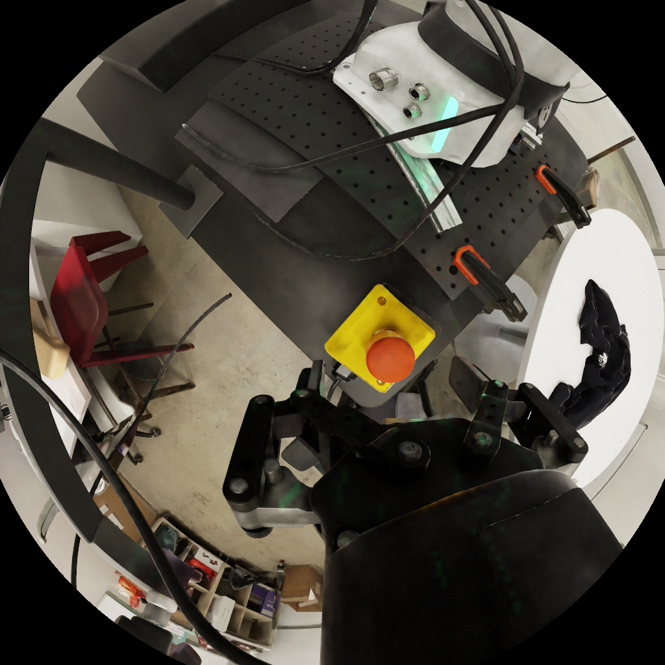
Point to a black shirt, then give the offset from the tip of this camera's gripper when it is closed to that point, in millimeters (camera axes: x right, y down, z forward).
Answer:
[576, 409], offset (523, 155, 192)

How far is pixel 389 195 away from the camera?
0.779 feet

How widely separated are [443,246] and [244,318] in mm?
1025

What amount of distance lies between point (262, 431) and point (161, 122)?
1.550 ft

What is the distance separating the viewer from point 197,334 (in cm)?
114.5

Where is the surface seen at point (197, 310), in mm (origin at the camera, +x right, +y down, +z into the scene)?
(-678, -112, 1124)

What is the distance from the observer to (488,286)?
235 mm

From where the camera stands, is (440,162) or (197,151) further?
(197,151)

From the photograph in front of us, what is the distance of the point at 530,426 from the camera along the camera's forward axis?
8.8cm

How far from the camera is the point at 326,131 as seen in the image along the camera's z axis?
0.225 m

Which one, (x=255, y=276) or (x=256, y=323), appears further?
(x=256, y=323)

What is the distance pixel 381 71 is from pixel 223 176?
0.711 ft

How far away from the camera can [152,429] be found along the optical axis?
1280 mm

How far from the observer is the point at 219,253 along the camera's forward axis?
10.51 inches

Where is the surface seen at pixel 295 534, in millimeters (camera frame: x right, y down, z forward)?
(-263, 1444, 1371)

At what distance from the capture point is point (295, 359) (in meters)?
1.140

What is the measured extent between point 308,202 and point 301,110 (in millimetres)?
133

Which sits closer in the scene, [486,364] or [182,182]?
[182,182]

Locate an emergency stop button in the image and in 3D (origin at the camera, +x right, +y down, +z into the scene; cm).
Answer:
(381, 362), at (3.5, 2.2, 17.6)
